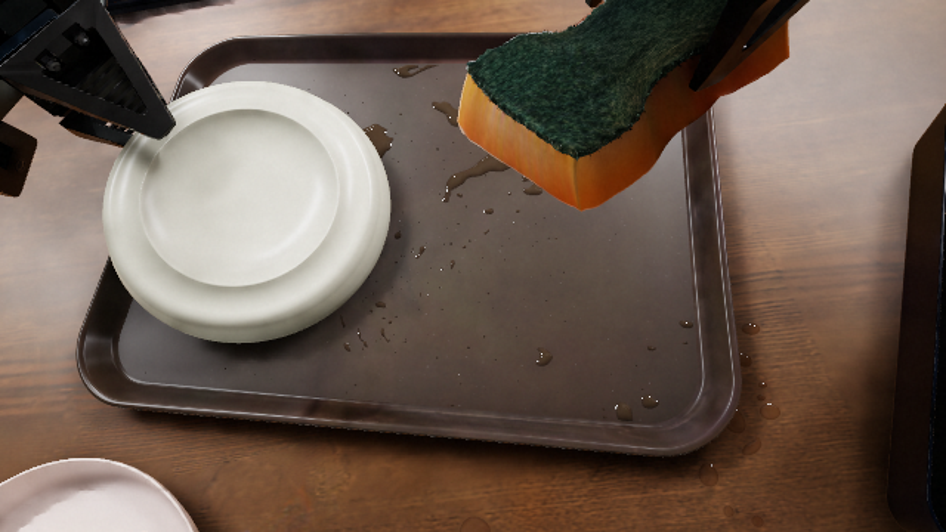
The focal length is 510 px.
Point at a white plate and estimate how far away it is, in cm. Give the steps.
Pixel: (283, 226)
Edge pixels: (102, 212), (389, 212)
Size in pixels = 389 - 102 = 287 px
True size ≈ 17.5 cm
Distance from the camera = focal length × true size / size in pixels = 510 × 17.5 / 287 = 31.1 cm
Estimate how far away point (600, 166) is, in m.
0.148
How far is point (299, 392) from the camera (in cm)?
31.8
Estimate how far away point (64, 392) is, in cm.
33.8
